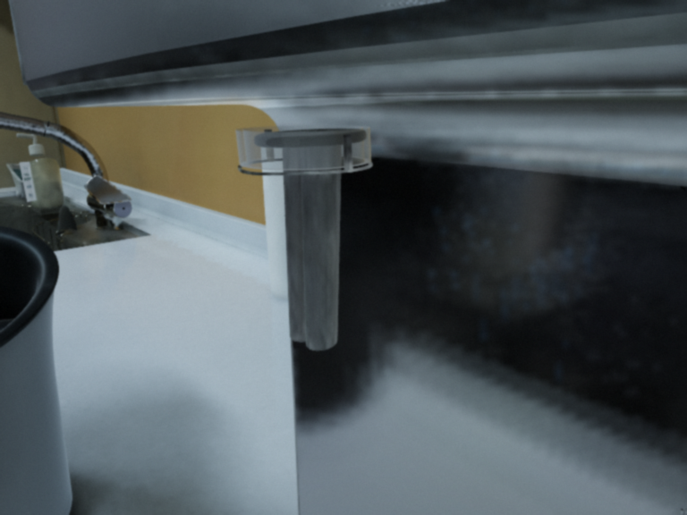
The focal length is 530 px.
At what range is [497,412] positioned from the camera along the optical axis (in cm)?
16.0

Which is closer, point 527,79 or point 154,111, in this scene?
point 527,79

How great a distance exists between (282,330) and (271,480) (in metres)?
0.26

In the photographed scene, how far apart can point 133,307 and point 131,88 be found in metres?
0.64

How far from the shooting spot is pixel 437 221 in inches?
6.43

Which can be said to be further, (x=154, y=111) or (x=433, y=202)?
(x=154, y=111)

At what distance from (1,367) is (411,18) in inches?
11.34

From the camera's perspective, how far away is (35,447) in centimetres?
29.5

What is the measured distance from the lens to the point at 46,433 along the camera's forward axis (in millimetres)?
306

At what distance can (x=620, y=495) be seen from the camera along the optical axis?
13.6 centimetres

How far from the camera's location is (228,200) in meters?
1.02

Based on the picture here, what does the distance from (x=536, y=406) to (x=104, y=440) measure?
378mm

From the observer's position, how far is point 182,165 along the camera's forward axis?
1.15 meters

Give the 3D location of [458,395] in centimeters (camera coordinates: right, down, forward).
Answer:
(3.7, 4.5, 17.1)

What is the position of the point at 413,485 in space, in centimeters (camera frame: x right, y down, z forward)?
(2.6, 8.4, 19.6)

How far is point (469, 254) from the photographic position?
157 millimetres

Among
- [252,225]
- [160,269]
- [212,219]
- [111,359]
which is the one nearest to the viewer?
[111,359]
